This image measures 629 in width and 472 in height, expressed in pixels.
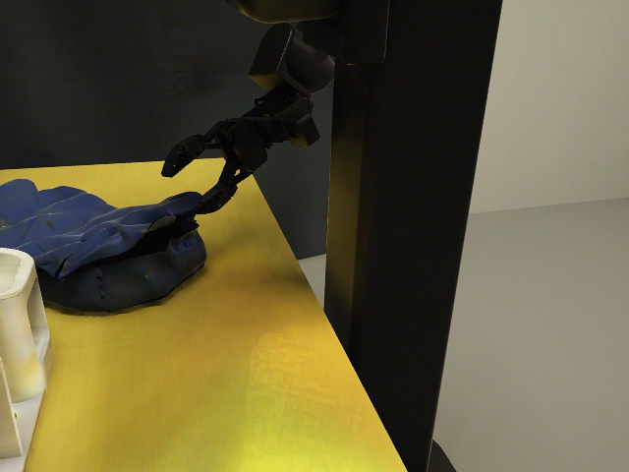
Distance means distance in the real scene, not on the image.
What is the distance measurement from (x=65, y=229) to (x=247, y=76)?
1277 millimetres

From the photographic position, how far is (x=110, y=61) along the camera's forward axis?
180.1cm

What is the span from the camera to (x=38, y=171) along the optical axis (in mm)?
1315

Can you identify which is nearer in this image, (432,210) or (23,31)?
(432,210)

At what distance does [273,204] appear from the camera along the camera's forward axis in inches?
92.40

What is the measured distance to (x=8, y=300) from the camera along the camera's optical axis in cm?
58.3

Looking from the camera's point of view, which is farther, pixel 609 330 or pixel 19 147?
pixel 609 330

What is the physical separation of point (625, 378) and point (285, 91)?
1.566 meters

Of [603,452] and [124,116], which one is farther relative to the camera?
[124,116]

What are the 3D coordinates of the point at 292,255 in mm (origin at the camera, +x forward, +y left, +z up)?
(978, 38, -33)

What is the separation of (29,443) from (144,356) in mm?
170

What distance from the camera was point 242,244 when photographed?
100.9 cm

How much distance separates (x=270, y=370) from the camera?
70.1 cm

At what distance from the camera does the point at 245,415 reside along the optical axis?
63.0 centimetres

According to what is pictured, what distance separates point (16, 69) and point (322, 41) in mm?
1321

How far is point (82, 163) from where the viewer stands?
1.903 meters

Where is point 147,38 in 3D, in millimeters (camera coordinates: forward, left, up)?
(1829, 534, 632)
